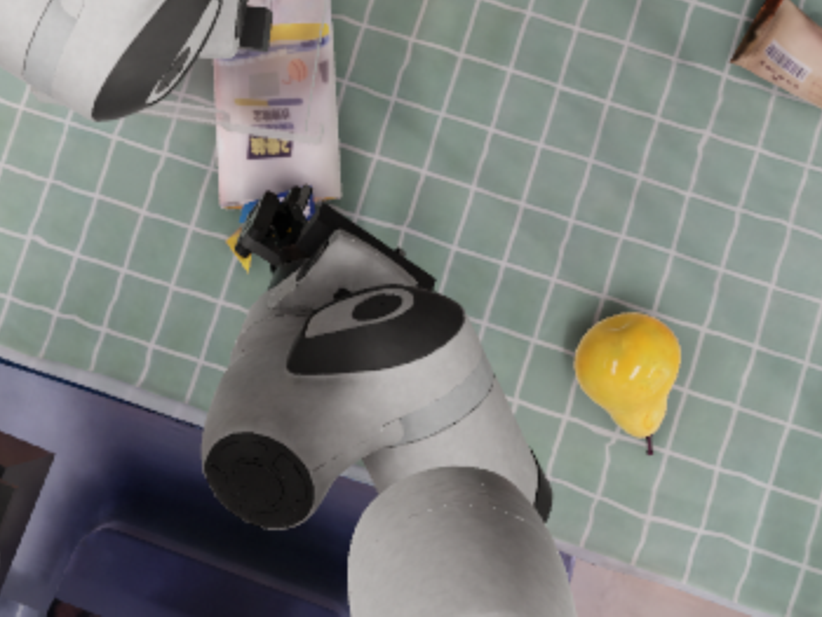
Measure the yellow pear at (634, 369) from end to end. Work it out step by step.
Physical size ≈ 7.6 cm
Endpoints: (592, 326), (666, 401)
Size in pixels = √((666 - 592)² + (401 - 326)²) = 105 px
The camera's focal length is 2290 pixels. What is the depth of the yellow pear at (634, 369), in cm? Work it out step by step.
Distance from the camera = focal length × physical size / size in pixels = 2290 × 7.6 / 105 = 165.8 cm
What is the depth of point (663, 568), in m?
1.72
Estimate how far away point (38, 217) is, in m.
1.79
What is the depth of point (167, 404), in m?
1.76
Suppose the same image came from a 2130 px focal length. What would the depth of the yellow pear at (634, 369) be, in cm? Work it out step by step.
Distance from the camera = focal length × physical size / size in pixels = 2130 × 7.6 / 105 = 154.2 cm
